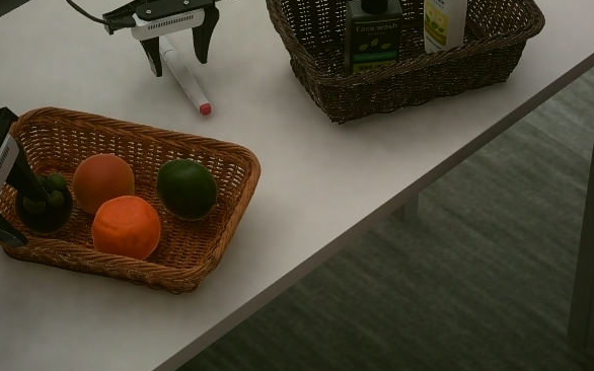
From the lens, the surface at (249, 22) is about 2.24 m away.
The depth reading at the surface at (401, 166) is 2.05 m.
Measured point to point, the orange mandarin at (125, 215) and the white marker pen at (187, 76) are 0.31 m apart.
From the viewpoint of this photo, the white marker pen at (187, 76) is 2.14 m away.
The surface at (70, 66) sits 2.19 m from the camera.
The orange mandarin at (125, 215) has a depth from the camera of 1.89 m.
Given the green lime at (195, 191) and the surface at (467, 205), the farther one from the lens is the surface at (467, 205).
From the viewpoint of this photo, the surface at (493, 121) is 2.11 m away.
